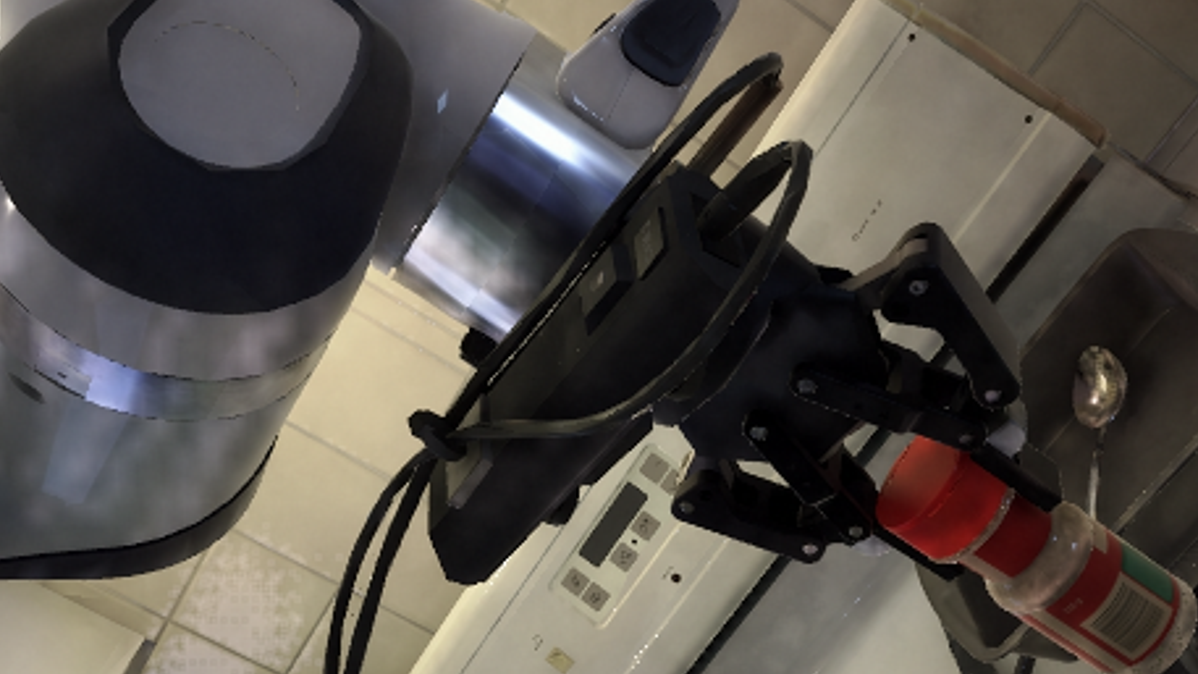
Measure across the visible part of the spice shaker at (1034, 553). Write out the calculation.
Physical size ~ 12.2 cm
Opposite edges: (896, 461), (1181, 651)
Size in the image = sqrt((1181 - 896)**2 + (651 - 461)**2) = 343 px
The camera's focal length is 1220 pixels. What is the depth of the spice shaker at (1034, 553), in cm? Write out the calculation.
Depth = focal length * physical size / size in the image = 1220 * 12.2 / 343 = 43.4 cm
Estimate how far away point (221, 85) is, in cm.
27.2
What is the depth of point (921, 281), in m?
0.364
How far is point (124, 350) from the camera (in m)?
0.278
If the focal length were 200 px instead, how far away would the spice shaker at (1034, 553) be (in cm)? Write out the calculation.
Depth = focal length * physical size / size in the image = 200 * 12.2 / 343 = 7.1 cm
